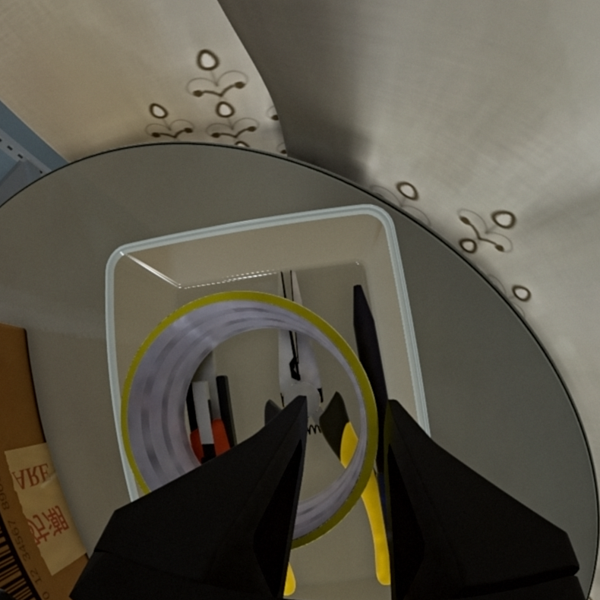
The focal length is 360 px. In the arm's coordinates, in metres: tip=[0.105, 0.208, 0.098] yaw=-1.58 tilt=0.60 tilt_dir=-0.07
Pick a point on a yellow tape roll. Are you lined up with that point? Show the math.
Yellow tape roll: pixel (160, 373)
Where the gripper would land, going straight down: (343, 400)
Gap right in the image ≈ -0.069 m
Gap up in the image ≈ 0.007 m
Image right, in the arm's axes = (cos(yaw), sin(yaw)) = (cos(-1.58), sin(-1.58)) = (-0.009, -1.000)
Image up, in the arm's axes = (-sin(yaw), cos(yaw)) = (1.000, -0.009)
Move = gap right * image right + gap up * image up = -0.069 * (-0.009, -1.000) + 0.007 * (1.000, -0.009) = (0.008, 0.069) m
New position = tip + move = (0.105, 0.208) + (0.008, 0.069) = (0.113, 0.277) m
Length of the move = sqrt(0.008^2 + 0.069^2) = 0.069 m
Lined up (within 0.02 m)? 0.069 >= 0.02, so no
